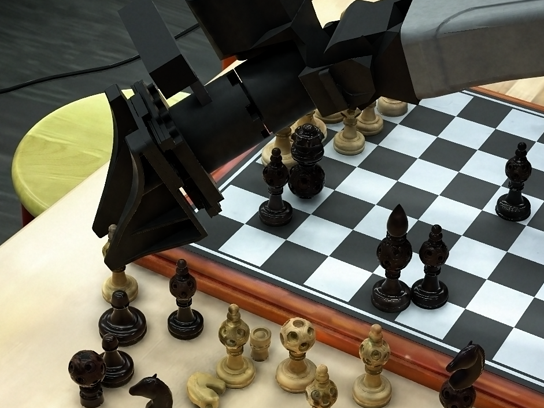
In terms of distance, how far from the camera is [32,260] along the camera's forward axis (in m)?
1.007

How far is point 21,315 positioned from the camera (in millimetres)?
955

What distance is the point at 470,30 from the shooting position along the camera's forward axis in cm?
80.9

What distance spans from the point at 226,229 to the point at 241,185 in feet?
0.201

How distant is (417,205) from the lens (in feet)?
3.392

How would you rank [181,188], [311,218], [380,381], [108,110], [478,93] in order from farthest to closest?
[108,110] → [478,93] → [181,188] → [311,218] → [380,381]

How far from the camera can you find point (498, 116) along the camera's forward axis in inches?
44.93

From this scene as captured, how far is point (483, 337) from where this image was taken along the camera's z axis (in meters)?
0.907

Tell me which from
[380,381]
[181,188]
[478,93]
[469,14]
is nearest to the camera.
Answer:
[469,14]

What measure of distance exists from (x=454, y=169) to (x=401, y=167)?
46 millimetres

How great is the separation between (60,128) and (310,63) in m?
0.914

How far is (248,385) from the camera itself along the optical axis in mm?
894

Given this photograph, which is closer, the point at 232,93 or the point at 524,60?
the point at 524,60

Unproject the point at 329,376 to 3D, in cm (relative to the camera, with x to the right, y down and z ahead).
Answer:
(4.2, 12.6, 90.3)

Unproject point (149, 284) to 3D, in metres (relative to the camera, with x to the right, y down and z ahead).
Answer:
(-0.098, 0.064, 0.984)

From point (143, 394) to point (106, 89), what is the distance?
24.5 centimetres

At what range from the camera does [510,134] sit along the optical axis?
1.117 metres

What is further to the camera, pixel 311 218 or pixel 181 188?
pixel 181 188

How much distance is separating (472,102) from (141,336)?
415mm

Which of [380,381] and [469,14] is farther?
[380,381]

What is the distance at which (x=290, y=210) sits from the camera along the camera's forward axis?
1.012m

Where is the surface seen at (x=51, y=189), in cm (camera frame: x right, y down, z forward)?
(-28.7, -1.8, 160.5)

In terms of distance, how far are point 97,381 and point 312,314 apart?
0.172m
